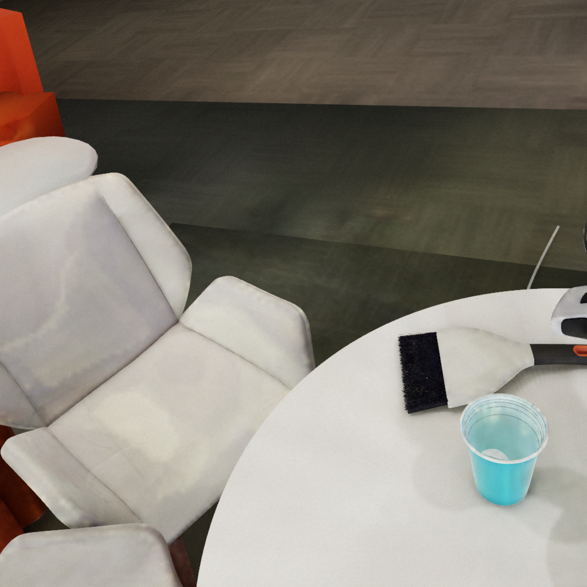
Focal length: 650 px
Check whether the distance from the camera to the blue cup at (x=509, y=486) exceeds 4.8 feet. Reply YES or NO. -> NO
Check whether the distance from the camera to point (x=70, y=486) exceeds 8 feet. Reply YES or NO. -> NO
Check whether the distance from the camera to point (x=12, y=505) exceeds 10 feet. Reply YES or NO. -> NO
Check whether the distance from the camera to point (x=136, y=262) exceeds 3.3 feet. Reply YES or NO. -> YES
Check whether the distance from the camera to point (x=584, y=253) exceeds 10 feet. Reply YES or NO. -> NO
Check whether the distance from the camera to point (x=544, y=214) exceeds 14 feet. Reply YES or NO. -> NO
